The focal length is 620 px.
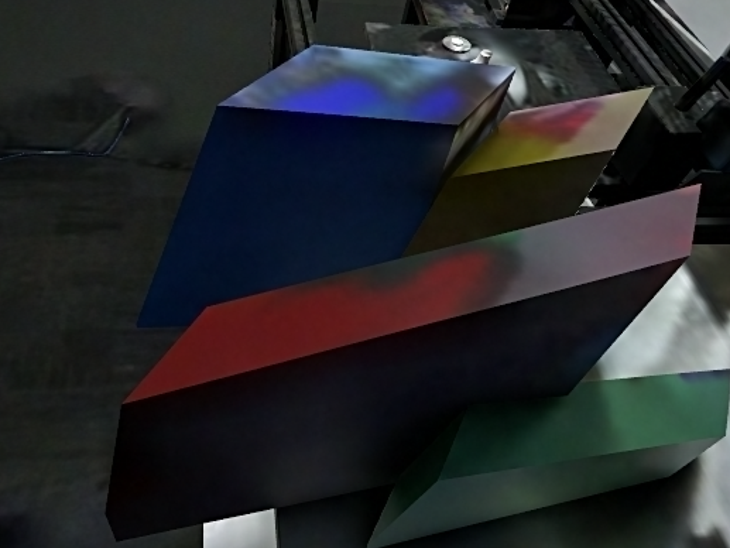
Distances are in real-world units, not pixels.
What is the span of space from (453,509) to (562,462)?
0.047m

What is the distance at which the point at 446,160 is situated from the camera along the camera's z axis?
26.1cm

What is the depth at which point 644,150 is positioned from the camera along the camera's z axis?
0.479 m

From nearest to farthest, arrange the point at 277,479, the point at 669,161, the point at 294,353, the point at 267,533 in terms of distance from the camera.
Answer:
the point at 294,353 → the point at 277,479 → the point at 669,161 → the point at 267,533

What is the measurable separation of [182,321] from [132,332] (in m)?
1.608

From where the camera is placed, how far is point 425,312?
0.606 feet

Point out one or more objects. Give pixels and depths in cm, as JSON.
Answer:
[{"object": "slanted box", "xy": [534, 307], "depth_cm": 19.1}, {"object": "green box", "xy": [461, 485], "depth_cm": 22.8}]

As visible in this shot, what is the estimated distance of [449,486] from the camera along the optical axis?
8.87 inches

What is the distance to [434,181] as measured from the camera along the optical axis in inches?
10.56

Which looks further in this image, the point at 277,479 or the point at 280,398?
the point at 277,479

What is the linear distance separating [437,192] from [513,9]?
0.503 m

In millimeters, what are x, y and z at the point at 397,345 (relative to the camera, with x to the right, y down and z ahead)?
(10, 21, 186)

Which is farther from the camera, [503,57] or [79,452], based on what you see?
[79,452]

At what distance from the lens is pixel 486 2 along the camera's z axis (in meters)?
1.229

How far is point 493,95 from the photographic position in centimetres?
27.2

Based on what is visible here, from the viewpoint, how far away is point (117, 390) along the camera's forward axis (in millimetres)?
1678

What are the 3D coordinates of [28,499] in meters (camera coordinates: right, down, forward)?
(-0.811, 0.543, 1.459)

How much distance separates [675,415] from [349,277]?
0.172 meters
